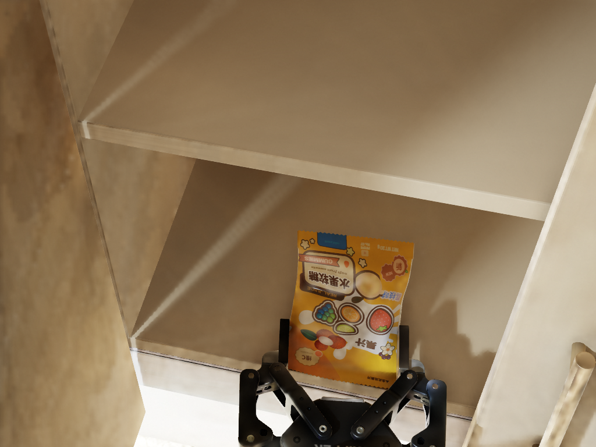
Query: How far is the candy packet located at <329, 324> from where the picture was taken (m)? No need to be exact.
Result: 0.80 m.
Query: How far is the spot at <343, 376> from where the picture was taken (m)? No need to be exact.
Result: 0.80 m.
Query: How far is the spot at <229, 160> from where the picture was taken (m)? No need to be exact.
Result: 0.63 m.
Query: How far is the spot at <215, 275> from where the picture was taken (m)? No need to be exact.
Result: 0.86 m.
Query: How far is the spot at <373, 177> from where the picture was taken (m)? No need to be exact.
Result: 0.61 m.
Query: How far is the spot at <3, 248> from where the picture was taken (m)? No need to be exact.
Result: 0.53 m.
